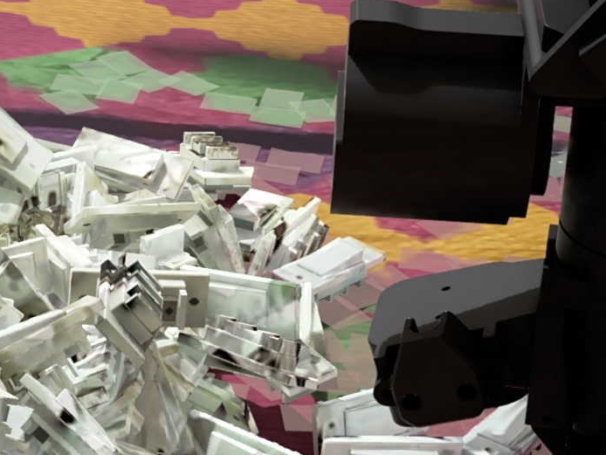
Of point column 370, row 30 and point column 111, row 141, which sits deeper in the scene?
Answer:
point column 111, row 141
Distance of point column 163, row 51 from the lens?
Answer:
about 4.4 ft
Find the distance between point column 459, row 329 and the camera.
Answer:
about 2.5 ft
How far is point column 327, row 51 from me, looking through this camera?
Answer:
about 4.4 ft
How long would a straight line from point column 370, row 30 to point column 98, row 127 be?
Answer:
about 1.7 ft
